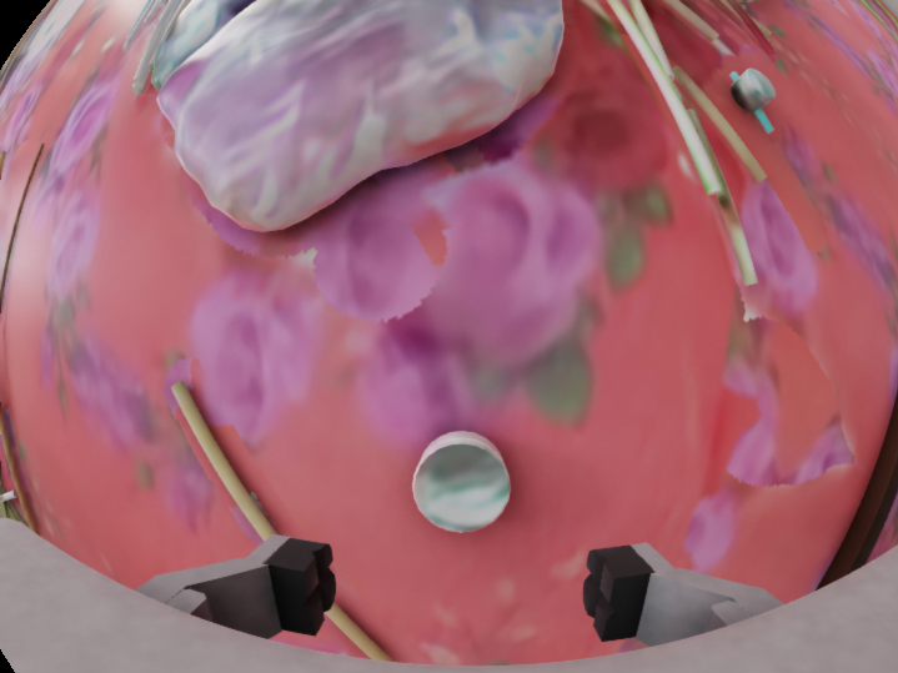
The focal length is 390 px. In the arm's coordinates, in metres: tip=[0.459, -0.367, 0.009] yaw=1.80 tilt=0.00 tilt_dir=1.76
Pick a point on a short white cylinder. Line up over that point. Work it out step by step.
Short white cylinder: at (468, 470)
Going straight down, the gripper lands at: (461, 488)
Gap right in the picture: about 0.003 m
Gap up in the picture: about 0.009 m
Picture right, in the arm's axes = (cos(yaw), sin(yaw)) = (cos(1.80), sin(1.80)) = (-0.227, 0.974)
Picture up, in the arm's axes = (-sin(yaw), cos(yaw)) = (-0.974, -0.227)
Move = gap right * picture right + gap up * picture up = 0.003 * (-0.227, 0.974) + 0.009 * (-0.974, -0.227) = (-0.009, 0.001) m
Target = tip + move = (0.459, -0.367) + (-0.009, 0.001) = (0.450, -0.366) m
Distance to move = sqrt((-0.009)^2 + 0.001^2) = 0.009 m
Lined up before moving (within 0.02 m)? 0.009 < 0.02, so yes
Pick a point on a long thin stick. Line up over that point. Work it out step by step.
Long thin stick: at (250, 507)
Going straight down, the gripper lands at: (461, 488)
Gap right in the picture: about -0.110 m
Gap up in the picture: about -0.027 m
Picture right, in the arm's axes = (cos(yaw), sin(yaw)) = (cos(1.80), sin(1.80)) = (-0.227, 0.974)
Picture up, in the arm's axes = (-sin(yaw), cos(yaw)) = (-0.974, -0.227)
Move = gap right * picture right + gap up * picture up = -0.110 * (-0.227, 0.974) + (-0.027) * (-0.974, -0.227) = (0.051, -0.101) m
Target = tip + move = (0.459, -0.367) + (0.051, -0.101) = (0.510, -0.468) m
Distance to move = sqrt(0.051^2 + (-0.101)^2) = 0.113 m
Lined up before moving (within 0.02 m)? 0.113 >= 0.02, so no
